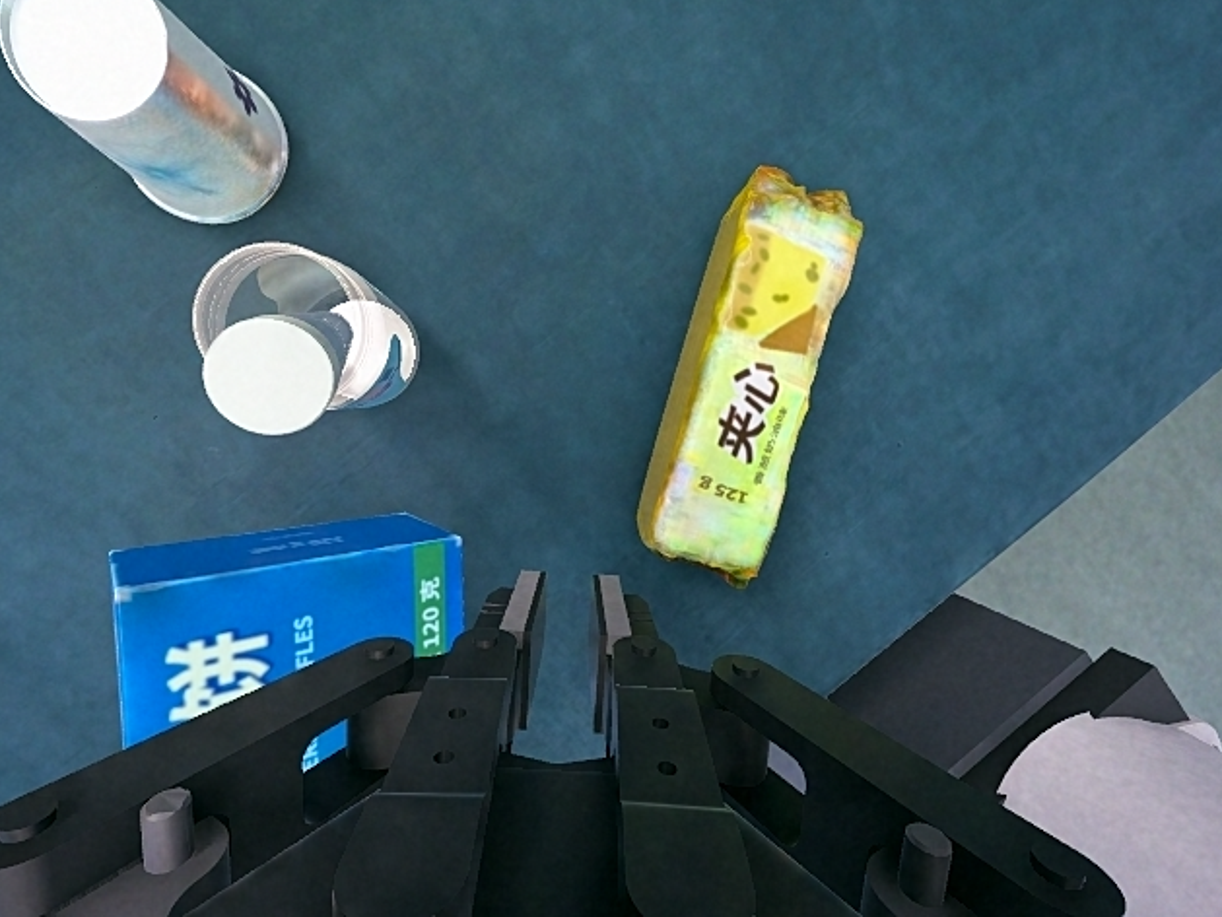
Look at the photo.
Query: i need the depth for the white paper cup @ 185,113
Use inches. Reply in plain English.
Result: The camera sees the white paper cup @ 185,113 at a depth of 8.8in.
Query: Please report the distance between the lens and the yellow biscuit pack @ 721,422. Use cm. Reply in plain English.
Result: The yellow biscuit pack @ 721,422 sits 27.6cm from the camera.
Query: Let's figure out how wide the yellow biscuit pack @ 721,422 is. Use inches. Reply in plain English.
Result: The yellow biscuit pack @ 721,422 has a width of 2.7in.
